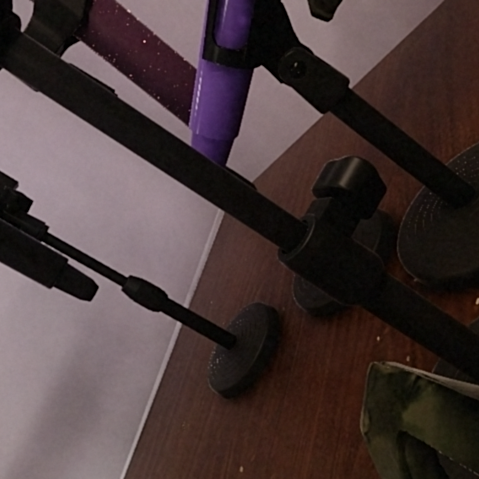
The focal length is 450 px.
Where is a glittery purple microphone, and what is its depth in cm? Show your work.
Location: (151, 75)
Edges: (126, 77), (159, 37)
Span in the image = sqrt((159 - 126)^2 + (77 - 37)^2) = 52 px
Real span ≈ 3.7 cm
Depth = focal length * real span / span in the image = 450 * 3.7 / 52 = 32.0 cm
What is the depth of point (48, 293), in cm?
70.3
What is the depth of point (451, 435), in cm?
6.2
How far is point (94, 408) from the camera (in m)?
0.67
